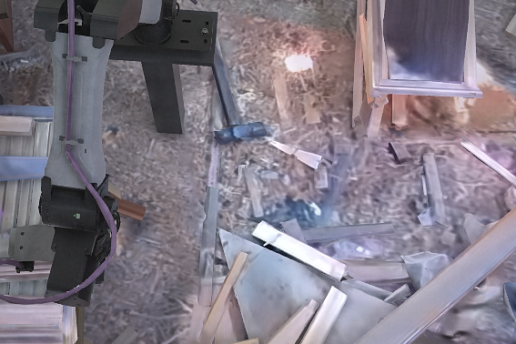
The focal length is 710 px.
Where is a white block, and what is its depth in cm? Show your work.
Pixel: (274, 235)
Opposite edges: (254, 226), (347, 275)
Size in the image = √((347 - 254)² + (275 - 226)²) = 105 px
True size ≈ 22.4 cm
Distance = focal length × true size / size in the image = 710 × 22.4 / 105 = 151.5 cm
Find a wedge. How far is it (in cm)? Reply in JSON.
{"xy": [301, 155], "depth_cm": 156.9}
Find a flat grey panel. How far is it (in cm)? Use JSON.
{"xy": [285, 290], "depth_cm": 140.7}
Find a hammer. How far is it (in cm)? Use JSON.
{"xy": [229, 111], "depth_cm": 158.7}
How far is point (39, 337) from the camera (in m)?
1.03
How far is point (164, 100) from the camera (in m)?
1.42
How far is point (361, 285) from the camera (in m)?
1.41
